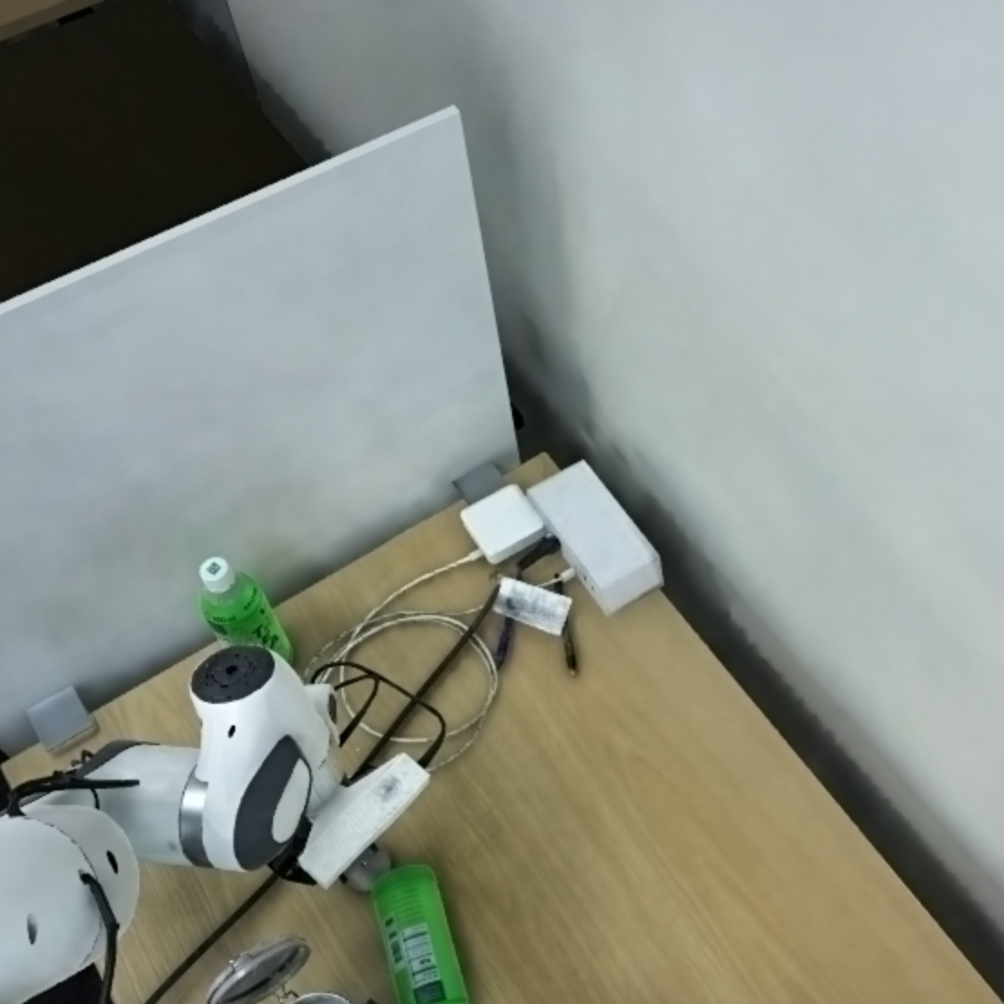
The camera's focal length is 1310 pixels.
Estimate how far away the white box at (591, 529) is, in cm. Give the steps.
True size ≈ 19.1 cm
Endpoints: (551, 475), (642, 598)
Size in pixels = √((642 − 551)² + (598 − 475)²) = 153 px
Distance = focal length × true size ÷ size in pixels = 1310 × 19.1 ÷ 153 = 163.5 cm
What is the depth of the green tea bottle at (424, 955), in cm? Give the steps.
True size ≈ 6.4 cm
Endpoints: (389, 964), (453, 948)
Size in pixels = √((453 − 389)² + (964 − 948)²) = 66 px
Distance = focal length × true size ÷ size in pixels = 1310 × 6.4 ÷ 66 = 127.0 cm
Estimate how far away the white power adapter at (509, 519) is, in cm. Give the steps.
True size ≈ 8.4 cm
Endpoints: (474, 540), (533, 506)
Size in pixels = √((533 − 474)² + (540 − 506)²) = 68 px
Distance = focal length × true size ÷ size in pixels = 1310 × 8.4 ÷ 68 = 161.8 cm
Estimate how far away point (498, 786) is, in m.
1.459
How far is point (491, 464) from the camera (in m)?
1.701
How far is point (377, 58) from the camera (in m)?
1.772
